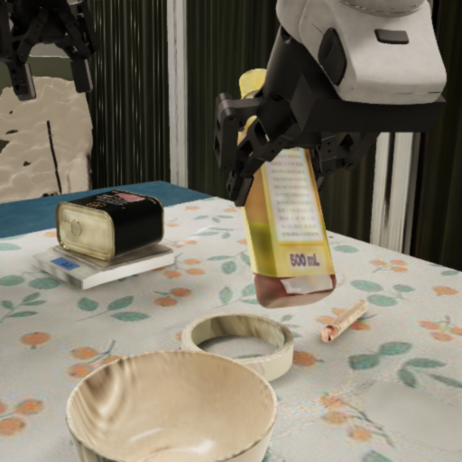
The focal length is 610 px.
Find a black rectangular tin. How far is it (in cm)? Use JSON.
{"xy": [97, 229], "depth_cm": 66.7}
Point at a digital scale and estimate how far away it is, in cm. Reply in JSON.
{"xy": [82, 271], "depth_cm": 65.2}
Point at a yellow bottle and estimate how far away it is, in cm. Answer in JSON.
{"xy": [289, 207], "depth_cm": 48.4}
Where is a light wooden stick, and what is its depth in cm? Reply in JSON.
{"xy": [346, 320], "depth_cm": 55.7}
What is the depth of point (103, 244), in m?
0.67
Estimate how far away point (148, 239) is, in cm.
70.1
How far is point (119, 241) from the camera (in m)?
0.66
